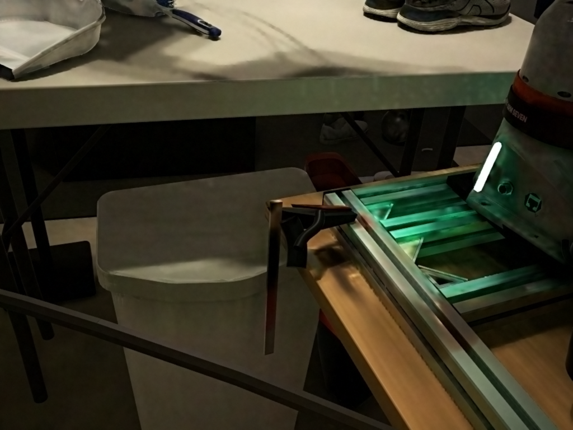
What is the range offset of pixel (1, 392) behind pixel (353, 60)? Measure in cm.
About 46.5 centimetres further away.
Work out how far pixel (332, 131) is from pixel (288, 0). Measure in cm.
The distance is about 132.2 centimetres.
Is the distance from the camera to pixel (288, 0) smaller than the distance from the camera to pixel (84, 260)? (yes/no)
Yes
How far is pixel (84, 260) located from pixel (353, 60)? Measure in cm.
Roughly 113.3 centimetres.
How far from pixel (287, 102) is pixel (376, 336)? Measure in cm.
~37.0 centimetres
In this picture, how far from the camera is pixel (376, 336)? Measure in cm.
I'd estimate 54.2 centimetres.
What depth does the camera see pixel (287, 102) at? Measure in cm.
The depth is 75.7 centimetres.
